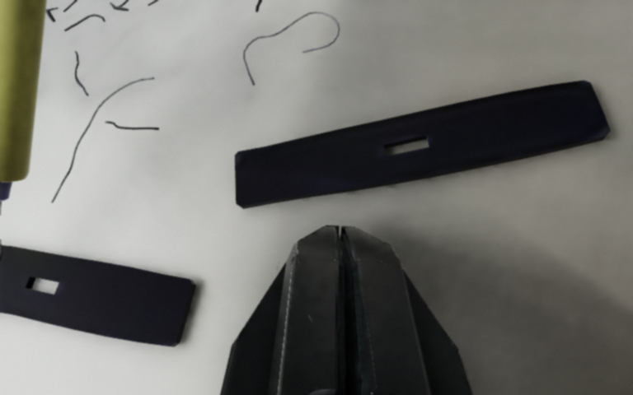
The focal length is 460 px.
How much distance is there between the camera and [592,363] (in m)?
0.10

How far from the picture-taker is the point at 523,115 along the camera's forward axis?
11.4 centimetres

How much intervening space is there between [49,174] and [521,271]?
0.14m

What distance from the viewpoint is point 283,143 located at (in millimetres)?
128

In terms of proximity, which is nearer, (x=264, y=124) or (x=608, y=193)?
(x=608, y=193)

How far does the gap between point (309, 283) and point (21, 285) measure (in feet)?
0.35

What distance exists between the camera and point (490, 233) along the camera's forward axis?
0.11 metres

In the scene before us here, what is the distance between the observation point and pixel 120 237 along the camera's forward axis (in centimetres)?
13.3

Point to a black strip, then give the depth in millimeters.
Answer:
[90,308], 125 millimeters

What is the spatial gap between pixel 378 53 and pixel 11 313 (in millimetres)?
129

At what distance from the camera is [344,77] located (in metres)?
0.13

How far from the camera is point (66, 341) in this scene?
0.13m

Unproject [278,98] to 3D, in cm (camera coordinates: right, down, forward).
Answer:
(-1.1, -3.0, 13.7)

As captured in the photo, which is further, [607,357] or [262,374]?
[607,357]

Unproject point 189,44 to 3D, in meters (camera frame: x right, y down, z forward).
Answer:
(-0.043, -0.051, 0.154)

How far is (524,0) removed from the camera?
0.13 metres

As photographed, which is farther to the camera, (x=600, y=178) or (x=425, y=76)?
(x=425, y=76)

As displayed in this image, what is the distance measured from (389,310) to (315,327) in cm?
1.1
